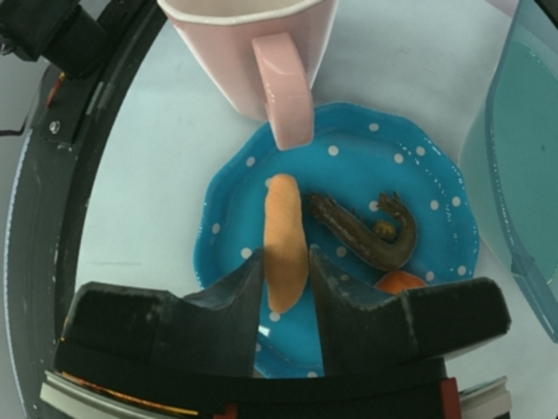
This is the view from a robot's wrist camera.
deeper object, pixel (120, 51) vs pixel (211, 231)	Pixel (120, 51)
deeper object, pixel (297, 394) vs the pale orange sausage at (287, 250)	The pale orange sausage at (287, 250)
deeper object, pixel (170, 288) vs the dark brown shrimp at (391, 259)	Pixel (170, 288)
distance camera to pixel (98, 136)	7.7 in
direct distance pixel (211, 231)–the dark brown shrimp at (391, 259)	4.5 in
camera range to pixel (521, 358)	6.0 in
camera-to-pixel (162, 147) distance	7.3 in
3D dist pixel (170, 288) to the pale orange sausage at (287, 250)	4.0 in
